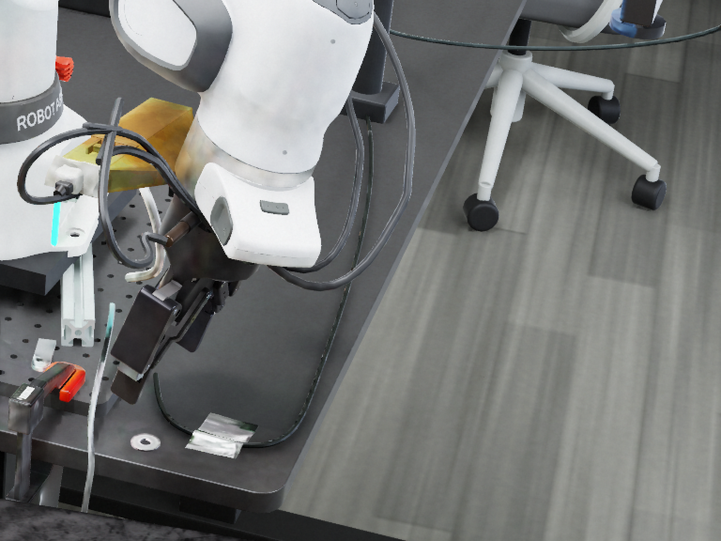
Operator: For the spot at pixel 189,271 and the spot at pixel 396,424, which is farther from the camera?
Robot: The spot at pixel 396,424
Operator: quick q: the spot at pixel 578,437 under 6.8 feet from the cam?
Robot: No
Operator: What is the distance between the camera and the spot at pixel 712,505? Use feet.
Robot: 10.6 feet
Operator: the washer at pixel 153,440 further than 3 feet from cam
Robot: Yes
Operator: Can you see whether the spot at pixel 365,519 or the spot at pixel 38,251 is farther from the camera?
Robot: The spot at pixel 365,519
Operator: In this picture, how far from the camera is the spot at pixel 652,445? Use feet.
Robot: 11.0 feet
